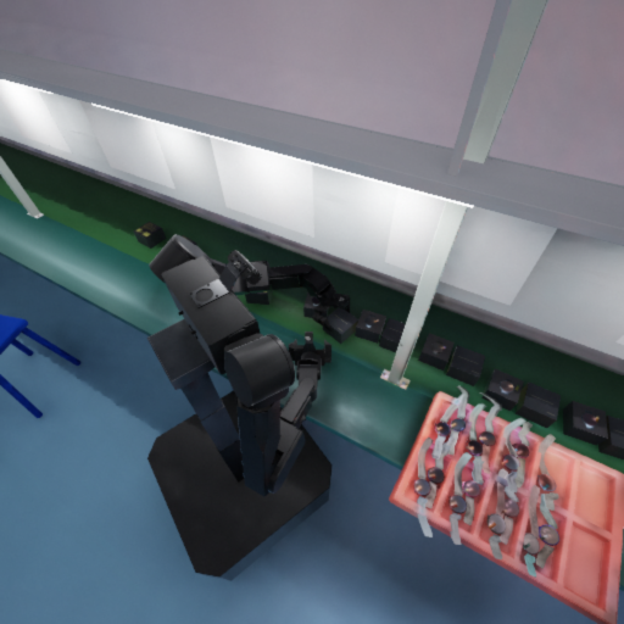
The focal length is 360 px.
Q: Distance of the grey strap watch at column 457, row 505 from the lens? Roughly is fine.
A: Relative to the camera, the grey strap watch at column 457, row 505 sits at a depth of 0.97 m.
Q: Of the blue stool at column 12, row 324 and the pink tray at column 596, row 590, is the latter farther from the camera? Yes or no?
A: no
Q: Note to self: check how much farther the point at column 600, row 484 is from the camera than the point at column 213, row 319. Roughly is fine.
A: Behind the point at column 213, row 319, at a greater camera distance, sits the point at column 600, row 484, by 0.25 m.
Q: How far does the point at column 461, row 396 lie from the point of view of this shot? Roughly is fine.
A: From the lens, the point at column 461, row 396 is about 1.17 m away.
Q: How far does the camera sit from the point at column 501, row 471? Roughly is fine.
A: The point at column 501, row 471 is at a depth of 1.02 m.
